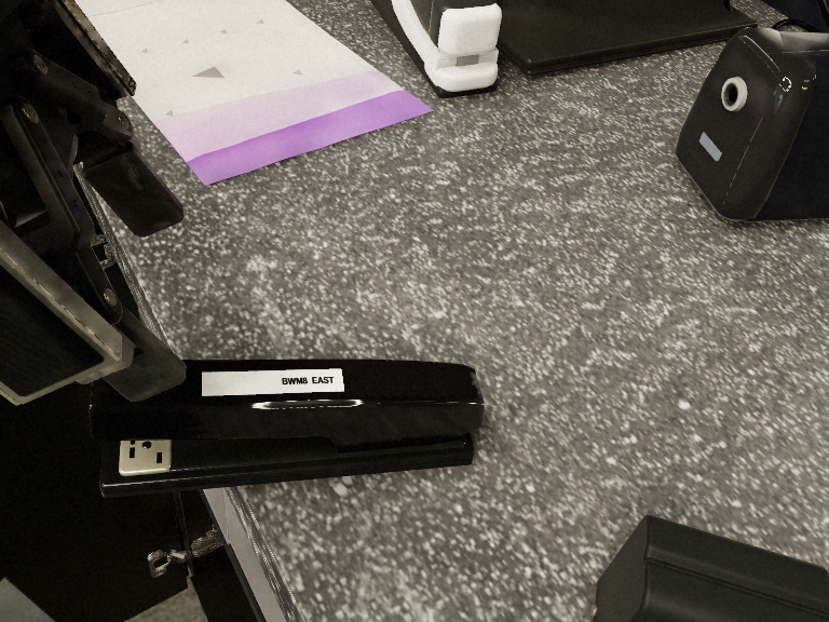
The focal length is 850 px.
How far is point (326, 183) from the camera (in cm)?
52.9
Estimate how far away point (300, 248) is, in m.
0.486
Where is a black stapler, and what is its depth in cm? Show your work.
Position in the image: (185, 443)
Opposite edges: (90, 433), (482, 398)
Size in pixels = √((482 − 90)² + (433 − 398)²) = 394 px
Real size ≈ 16.4 cm
Depth = focal length × real size / size in pixels = 850 × 16.4 / 394 = 35.4 cm
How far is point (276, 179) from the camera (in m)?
0.526
